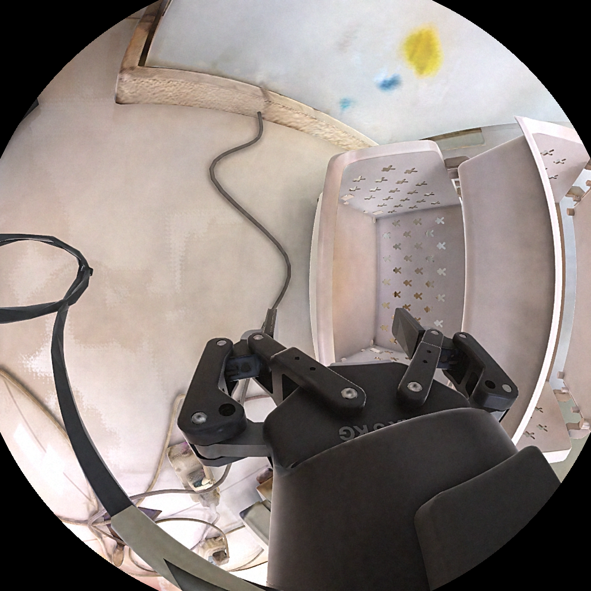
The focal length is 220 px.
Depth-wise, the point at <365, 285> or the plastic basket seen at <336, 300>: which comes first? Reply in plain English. the plastic basket seen at <336, 300>
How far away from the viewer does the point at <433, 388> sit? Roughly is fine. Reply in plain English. Maybe 3 inches.
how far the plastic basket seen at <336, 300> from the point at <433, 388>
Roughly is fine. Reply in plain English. Close to 12 inches.
